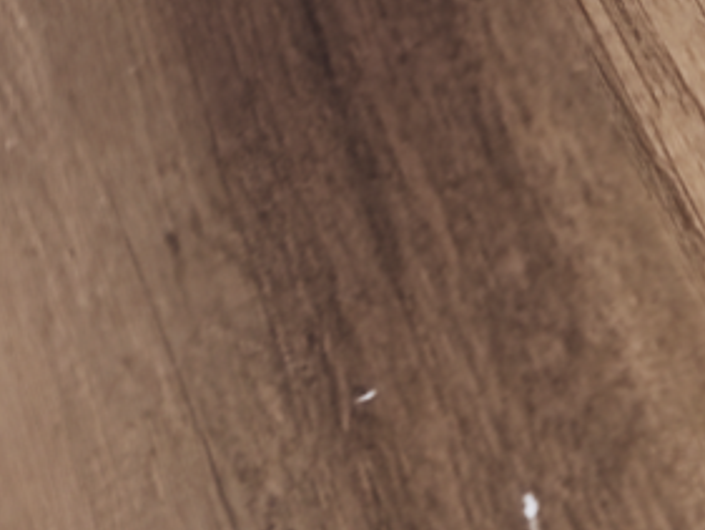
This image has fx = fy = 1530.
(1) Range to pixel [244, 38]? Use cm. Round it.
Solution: 38 cm
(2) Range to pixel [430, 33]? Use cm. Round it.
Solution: 35 cm
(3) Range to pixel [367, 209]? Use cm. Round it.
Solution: 35 cm
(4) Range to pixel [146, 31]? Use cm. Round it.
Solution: 40 cm
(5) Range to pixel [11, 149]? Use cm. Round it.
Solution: 44 cm
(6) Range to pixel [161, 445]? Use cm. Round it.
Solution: 39 cm
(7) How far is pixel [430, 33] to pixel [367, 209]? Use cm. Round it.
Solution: 4 cm
